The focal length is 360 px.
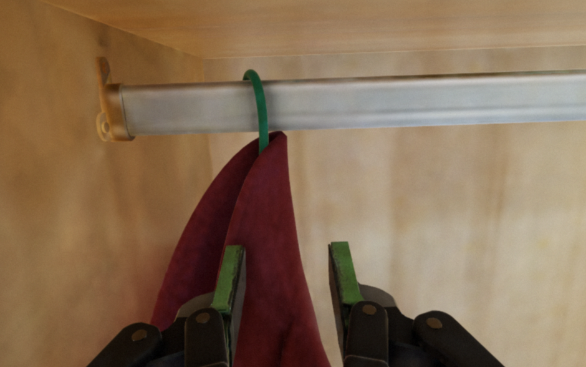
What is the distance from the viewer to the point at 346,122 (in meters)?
0.207

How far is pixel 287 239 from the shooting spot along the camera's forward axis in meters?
0.189

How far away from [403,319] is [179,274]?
0.140m

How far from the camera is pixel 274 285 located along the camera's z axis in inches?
6.89

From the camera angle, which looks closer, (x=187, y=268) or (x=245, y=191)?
(x=245, y=191)

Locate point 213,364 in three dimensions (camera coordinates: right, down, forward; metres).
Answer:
(-0.021, 0.049, 0.095)

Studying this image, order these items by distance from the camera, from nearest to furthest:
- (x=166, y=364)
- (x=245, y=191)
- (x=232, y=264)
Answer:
(x=166, y=364) → (x=232, y=264) → (x=245, y=191)

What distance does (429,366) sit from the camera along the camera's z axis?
108 mm

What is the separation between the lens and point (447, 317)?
0.361ft

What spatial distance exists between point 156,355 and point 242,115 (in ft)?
0.439

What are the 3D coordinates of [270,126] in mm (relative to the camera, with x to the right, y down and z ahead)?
(-13, -33, 207)

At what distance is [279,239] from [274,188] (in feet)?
0.090

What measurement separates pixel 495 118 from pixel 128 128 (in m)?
0.212

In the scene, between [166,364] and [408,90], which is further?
[408,90]

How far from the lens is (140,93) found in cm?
20.1

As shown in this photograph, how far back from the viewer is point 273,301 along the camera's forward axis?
0.173 metres

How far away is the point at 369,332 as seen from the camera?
0.107 metres
